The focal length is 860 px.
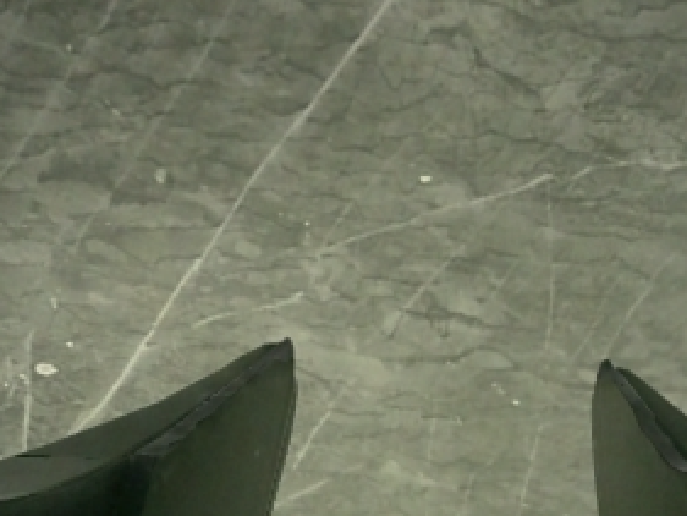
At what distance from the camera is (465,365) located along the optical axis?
336mm

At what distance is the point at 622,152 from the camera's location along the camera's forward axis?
1.008 feet

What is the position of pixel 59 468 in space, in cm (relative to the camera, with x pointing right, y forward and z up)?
(-2.6, 8.5, -2.0)

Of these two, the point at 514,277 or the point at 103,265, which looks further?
the point at 103,265

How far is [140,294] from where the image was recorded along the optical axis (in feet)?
1.153

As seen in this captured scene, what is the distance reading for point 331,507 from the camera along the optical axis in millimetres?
361

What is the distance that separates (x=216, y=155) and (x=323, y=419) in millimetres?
112

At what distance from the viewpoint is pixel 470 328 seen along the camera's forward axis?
0.332 meters

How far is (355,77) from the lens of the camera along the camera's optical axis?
1.042 ft

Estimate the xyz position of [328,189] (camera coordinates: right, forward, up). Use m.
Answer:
(-0.004, 0.329, 0.025)

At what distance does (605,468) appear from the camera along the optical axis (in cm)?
13.1

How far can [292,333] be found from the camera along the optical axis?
345mm

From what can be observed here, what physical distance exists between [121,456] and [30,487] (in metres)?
0.014

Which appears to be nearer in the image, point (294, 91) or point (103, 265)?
point (294, 91)

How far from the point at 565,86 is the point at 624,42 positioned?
0.083 feet

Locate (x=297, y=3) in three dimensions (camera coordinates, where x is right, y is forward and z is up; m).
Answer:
(-0.015, 0.315, 0.089)

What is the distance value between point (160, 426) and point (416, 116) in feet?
0.765

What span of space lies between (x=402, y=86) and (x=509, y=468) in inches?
6.23

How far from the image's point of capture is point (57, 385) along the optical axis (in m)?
0.367

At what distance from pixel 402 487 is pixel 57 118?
195 millimetres
